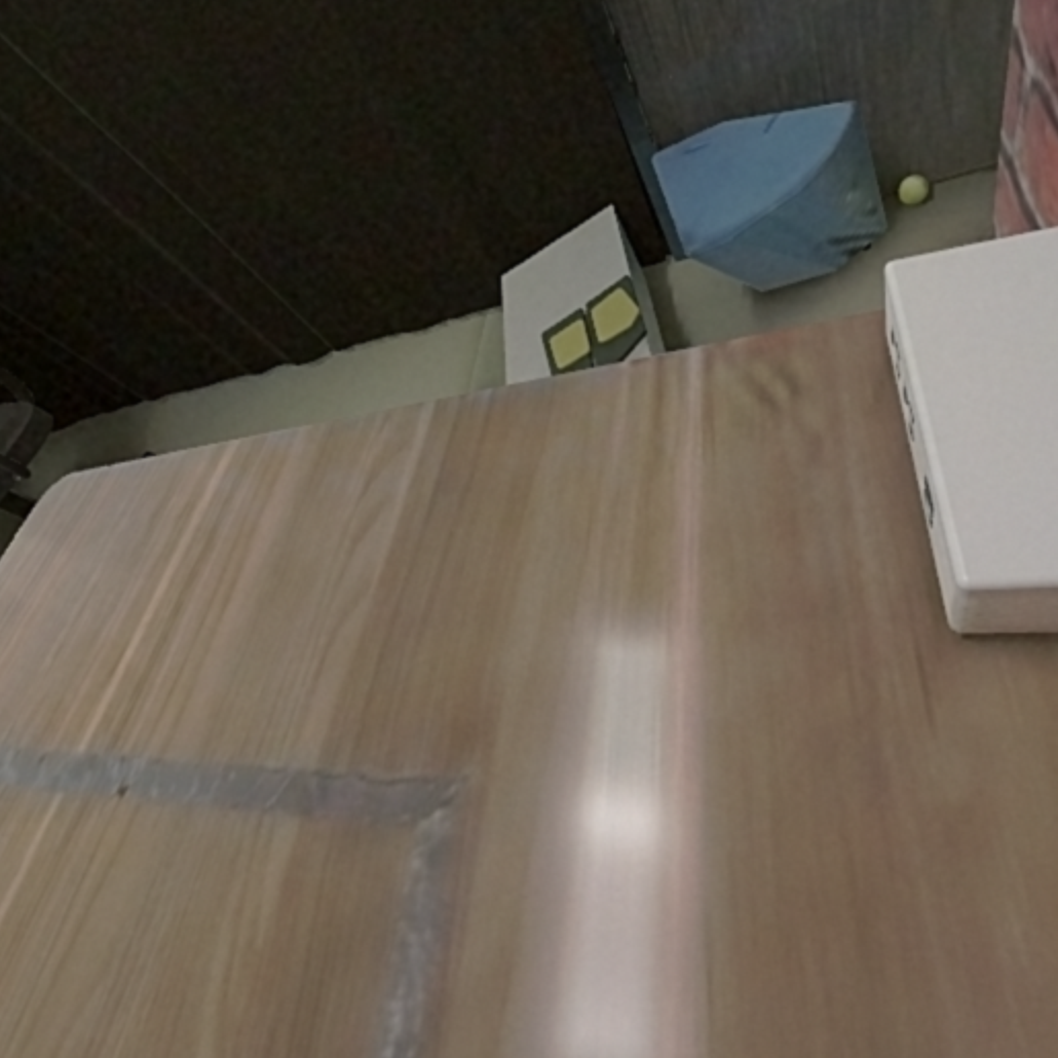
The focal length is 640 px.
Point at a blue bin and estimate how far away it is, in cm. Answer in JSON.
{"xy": [769, 198], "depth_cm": 118.0}
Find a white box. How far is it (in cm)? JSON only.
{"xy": [1038, 473], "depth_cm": 19.1}
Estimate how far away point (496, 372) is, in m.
1.777
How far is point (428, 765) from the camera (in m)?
0.268
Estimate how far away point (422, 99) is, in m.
1.401
